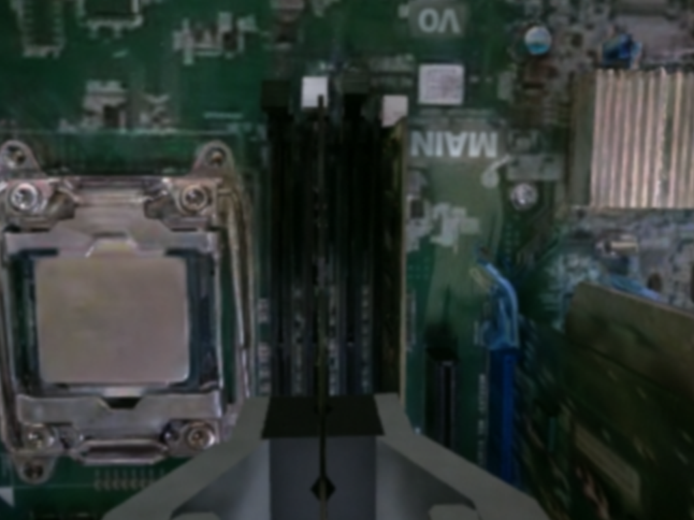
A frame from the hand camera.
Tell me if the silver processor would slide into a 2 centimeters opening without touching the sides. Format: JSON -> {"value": false}
